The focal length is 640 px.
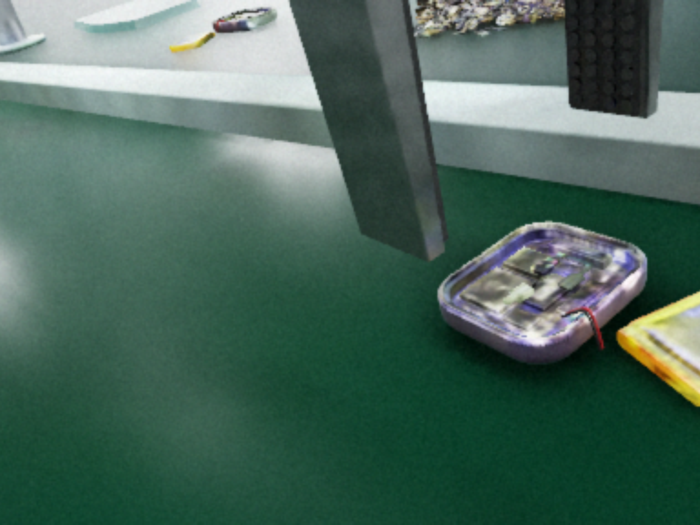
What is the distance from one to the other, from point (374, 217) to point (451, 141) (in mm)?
138

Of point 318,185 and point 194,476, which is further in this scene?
point 318,185

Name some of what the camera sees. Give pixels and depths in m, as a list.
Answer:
- flat translucent sheet [141,11]: 0.701 m

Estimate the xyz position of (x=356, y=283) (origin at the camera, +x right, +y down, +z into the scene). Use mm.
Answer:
(2, 7, 207)

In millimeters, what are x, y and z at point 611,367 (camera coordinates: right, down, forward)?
(62, 25, 152)

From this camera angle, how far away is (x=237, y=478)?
0.489 feet

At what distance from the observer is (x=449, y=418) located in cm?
15.0

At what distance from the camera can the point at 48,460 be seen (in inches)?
6.64

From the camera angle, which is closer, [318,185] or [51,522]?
[51,522]

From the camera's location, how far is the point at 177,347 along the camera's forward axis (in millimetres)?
199

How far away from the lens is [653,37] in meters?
0.15

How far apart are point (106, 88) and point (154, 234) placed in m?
0.22

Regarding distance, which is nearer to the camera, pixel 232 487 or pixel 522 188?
pixel 232 487

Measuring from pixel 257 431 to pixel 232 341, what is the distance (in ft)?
0.13

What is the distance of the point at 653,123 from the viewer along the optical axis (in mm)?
212

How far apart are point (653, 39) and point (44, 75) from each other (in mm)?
529

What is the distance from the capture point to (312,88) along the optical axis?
33.6 centimetres

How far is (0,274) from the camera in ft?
0.90
